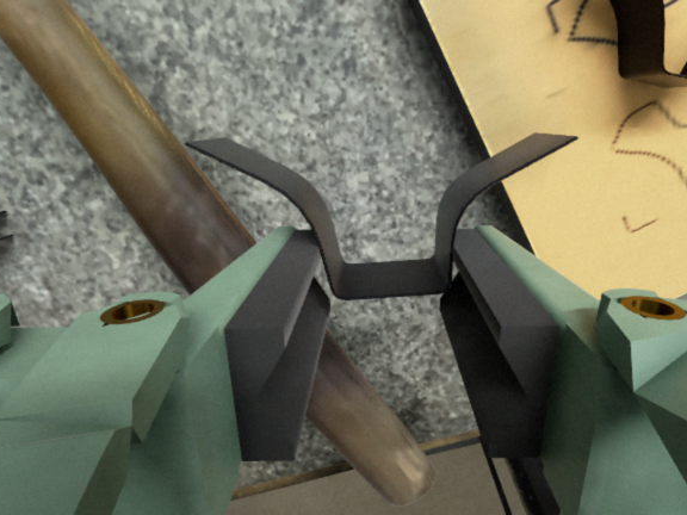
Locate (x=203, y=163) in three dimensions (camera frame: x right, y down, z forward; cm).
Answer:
(-5.5, -3.7, 17.3)

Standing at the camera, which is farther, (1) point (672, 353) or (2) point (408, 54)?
(2) point (408, 54)

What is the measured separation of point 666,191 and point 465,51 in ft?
0.309

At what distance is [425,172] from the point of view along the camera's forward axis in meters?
0.170

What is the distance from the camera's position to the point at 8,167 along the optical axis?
0.178 meters

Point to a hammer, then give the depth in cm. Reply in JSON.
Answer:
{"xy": [167, 209], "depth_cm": 15.7}

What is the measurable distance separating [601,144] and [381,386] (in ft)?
0.472

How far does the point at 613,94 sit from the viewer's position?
0.139 metres

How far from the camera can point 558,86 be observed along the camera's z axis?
139 mm

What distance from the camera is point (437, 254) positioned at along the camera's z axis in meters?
0.104

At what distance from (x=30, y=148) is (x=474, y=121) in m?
0.170

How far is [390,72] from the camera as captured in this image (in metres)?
0.158

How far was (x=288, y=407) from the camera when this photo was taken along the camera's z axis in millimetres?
63

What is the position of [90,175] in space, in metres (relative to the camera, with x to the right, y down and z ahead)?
(-0.100, -0.033, 0.177)

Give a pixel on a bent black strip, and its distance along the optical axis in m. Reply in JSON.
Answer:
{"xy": [465, 188], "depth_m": 0.089}

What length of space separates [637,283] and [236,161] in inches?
6.50

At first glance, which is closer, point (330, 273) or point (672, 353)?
point (672, 353)

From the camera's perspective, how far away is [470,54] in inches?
5.42

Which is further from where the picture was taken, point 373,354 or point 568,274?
point 373,354
